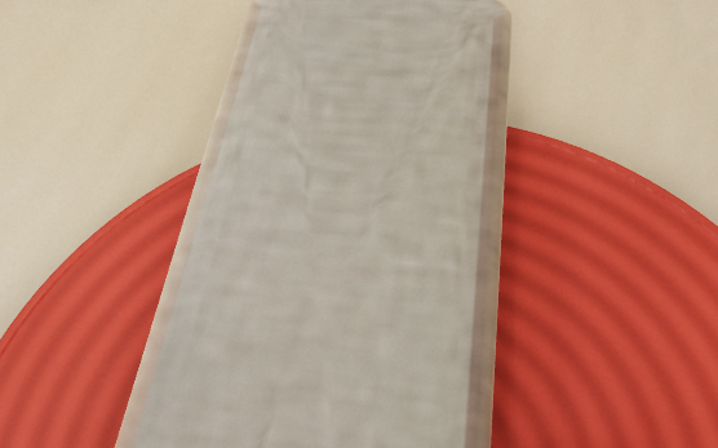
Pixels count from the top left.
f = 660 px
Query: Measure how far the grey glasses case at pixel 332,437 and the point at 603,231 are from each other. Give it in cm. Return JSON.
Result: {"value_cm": 8.0}
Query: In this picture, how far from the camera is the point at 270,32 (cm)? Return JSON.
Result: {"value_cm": 14.5}
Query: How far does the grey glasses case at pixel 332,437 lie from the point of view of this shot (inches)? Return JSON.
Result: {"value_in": 3.8}
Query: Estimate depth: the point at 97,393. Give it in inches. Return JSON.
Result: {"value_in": 5.1}
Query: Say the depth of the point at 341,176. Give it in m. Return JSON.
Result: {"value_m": 0.123}
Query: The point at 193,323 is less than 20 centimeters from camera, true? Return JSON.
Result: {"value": true}
